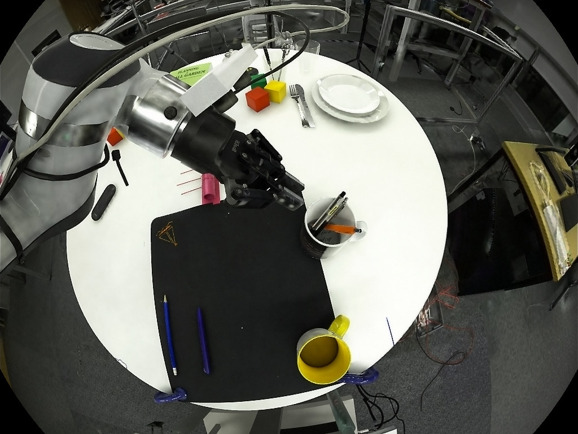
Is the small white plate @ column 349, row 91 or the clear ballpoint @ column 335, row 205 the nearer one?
the clear ballpoint
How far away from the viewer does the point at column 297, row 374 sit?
roughly 35.5 cm
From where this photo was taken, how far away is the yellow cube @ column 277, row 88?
roughly 57.0 cm
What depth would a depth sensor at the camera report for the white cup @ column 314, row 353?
roughly 36.3 cm
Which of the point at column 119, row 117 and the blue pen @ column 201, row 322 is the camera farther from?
the blue pen @ column 201, row 322
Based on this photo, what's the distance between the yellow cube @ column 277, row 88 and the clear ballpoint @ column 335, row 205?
roughly 41.7 cm
